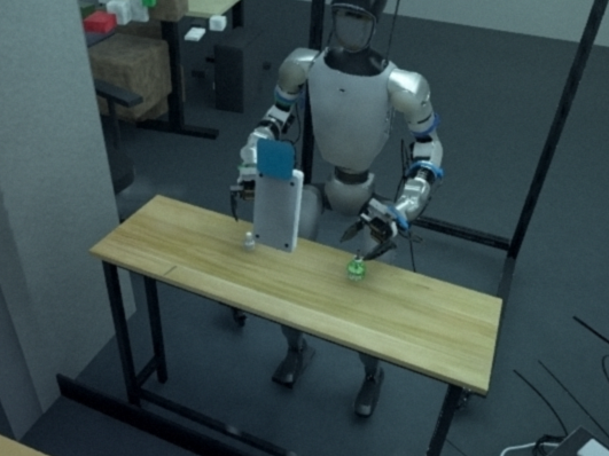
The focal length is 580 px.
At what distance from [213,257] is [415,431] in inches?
35.99

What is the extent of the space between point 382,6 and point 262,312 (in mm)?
720

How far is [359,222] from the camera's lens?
4.541ft

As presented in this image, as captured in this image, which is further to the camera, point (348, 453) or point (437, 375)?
point (348, 453)

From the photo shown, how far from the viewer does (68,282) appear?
5.751ft

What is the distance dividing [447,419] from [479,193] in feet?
6.570

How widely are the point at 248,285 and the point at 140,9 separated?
1.867m

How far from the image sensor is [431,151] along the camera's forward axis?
1.444 metres

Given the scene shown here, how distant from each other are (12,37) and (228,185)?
5.544ft

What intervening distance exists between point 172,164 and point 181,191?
0.289 m

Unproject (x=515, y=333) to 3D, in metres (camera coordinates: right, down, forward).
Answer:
(0.809, 0.407, 2.222)

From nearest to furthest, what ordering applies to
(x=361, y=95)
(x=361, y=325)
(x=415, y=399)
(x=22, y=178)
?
(x=361, y=325) < (x=361, y=95) < (x=22, y=178) < (x=415, y=399)

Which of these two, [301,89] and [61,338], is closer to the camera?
[301,89]

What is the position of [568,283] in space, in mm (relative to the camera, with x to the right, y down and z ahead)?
(1130, 239, 2491)

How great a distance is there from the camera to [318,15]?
7.107 feet

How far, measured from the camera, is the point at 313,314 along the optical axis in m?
1.284

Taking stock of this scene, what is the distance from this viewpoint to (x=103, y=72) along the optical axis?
2860 millimetres

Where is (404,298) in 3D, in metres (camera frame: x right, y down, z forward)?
(0.233, 0.165, 1.347)

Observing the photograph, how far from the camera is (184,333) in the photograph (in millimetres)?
2113

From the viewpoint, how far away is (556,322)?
2.288m

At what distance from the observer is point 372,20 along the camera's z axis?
1.258 meters

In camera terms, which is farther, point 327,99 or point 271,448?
point 271,448

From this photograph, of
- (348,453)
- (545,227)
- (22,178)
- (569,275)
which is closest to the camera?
(22,178)
